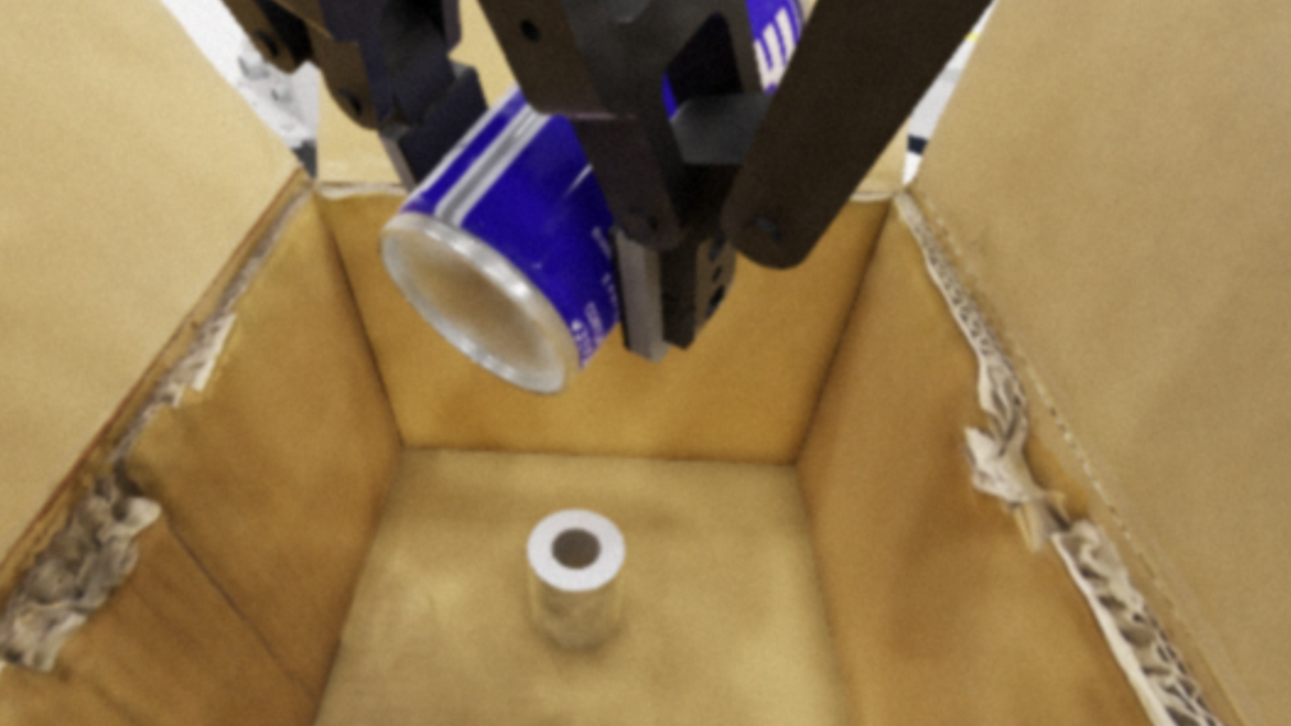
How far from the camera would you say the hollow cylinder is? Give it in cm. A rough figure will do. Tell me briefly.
Around 26cm.
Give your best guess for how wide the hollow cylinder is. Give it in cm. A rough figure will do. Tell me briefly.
4cm, roughly.
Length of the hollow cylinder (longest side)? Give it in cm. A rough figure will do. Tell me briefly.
6cm.
